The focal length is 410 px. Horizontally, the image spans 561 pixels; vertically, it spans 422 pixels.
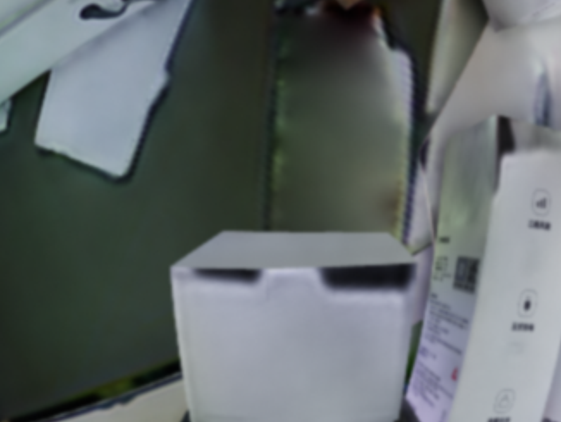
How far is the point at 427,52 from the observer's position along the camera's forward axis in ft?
0.81

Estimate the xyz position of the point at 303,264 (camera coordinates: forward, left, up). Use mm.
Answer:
(110, -6, -15)

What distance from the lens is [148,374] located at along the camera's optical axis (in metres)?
0.26

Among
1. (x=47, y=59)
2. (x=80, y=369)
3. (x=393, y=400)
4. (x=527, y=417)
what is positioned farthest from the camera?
(x=80, y=369)

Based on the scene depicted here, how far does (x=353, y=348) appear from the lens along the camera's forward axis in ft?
0.37

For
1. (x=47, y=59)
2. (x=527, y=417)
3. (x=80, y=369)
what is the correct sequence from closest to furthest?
(x=527, y=417) < (x=47, y=59) < (x=80, y=369)

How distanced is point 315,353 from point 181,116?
18.3 cm

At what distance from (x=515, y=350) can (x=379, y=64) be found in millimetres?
191

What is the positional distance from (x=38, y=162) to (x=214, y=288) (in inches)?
8.33

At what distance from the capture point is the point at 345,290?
109 millimetres

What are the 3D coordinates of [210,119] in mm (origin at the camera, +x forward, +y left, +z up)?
(247, 44, 56)

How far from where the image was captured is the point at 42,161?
0.810 ft

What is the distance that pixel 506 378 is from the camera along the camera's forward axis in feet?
0.56

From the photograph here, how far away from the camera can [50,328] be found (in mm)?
254

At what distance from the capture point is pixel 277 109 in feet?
0.81

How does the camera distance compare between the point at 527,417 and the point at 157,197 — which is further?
the point at 157,197

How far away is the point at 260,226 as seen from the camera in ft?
0.82

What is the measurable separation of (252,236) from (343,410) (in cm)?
6.9

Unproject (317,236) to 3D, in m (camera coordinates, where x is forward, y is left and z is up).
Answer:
(0.149, -0.013, -0.010)

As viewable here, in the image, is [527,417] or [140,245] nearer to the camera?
[527,417]

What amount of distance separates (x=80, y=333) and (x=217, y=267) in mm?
205

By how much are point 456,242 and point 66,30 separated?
26.8 centimetres

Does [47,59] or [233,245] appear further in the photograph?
[47,59]
